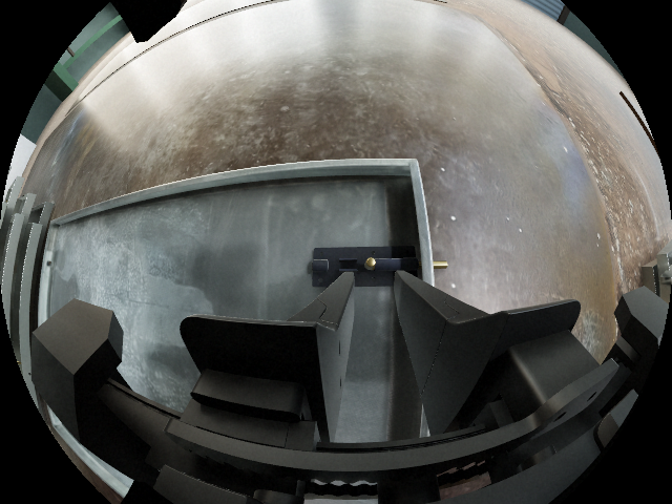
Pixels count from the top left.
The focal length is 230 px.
Operator: Could you estimate how far pixel x=96, y=293 is from the camera?
Robot: 17.4 centimetres
Operator: Is pixel x=137, y=207 nearer to the point the photo was taken from than pixel x=114, y=365? Write 1 for yes and 0 for no.
Robot: 0
Operator: At what distance from the camera does pixel x=437, y=357 appear?
Robot: 6.0 centimetres
Operator: Tell me the distance from the viewpoint to pixel x=411, y=166.
Robot: 15.6 centimetres
Operator: What's the distance to pixel x=396, y=347 from the camera position?
Robot: 14.9 centimetres
